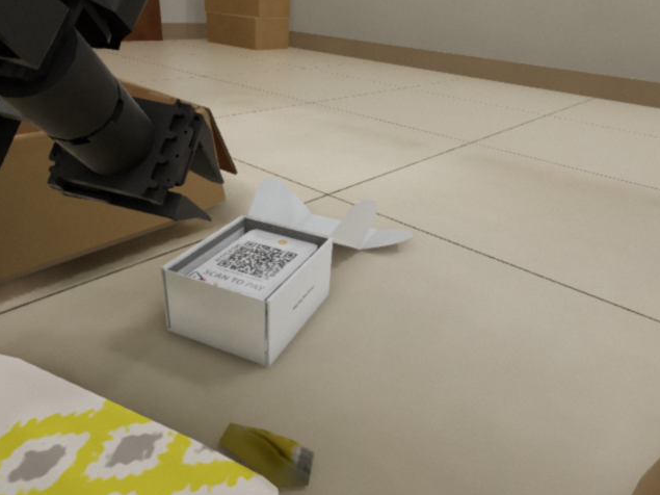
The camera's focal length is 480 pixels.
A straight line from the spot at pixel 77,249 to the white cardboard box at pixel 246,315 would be 26.7 cm long.
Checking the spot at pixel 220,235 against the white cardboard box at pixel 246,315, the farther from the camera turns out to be the spot at pixel 220,235.
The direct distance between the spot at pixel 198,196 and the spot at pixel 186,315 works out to 26.2 cm.
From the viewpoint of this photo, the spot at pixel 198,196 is 72.1 cm away.
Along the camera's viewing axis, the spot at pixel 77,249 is 59.5 cm out.
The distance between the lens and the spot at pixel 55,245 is 57.6 cm.
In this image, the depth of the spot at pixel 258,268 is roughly 52.7 cm.
